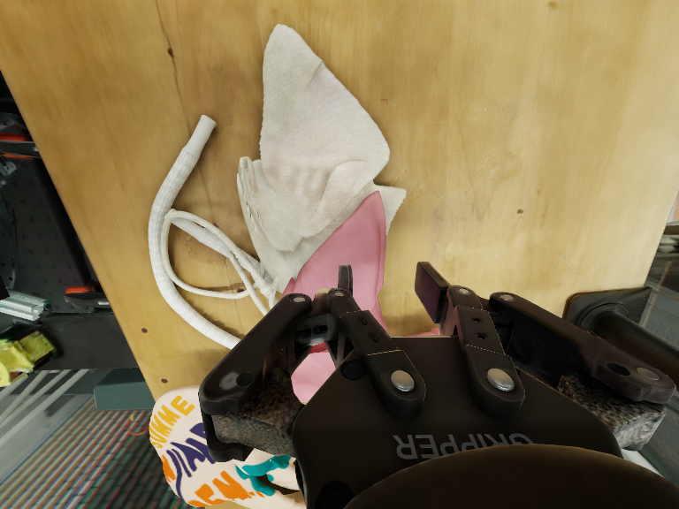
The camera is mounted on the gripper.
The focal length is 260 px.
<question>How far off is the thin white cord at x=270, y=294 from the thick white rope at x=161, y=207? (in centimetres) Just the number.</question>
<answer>12.9</answer>
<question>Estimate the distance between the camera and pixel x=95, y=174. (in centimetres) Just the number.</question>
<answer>24.0</answer>
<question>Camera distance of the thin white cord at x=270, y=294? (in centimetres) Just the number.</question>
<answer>24.1</answer>
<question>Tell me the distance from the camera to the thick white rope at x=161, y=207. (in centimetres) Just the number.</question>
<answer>23.7</answer>
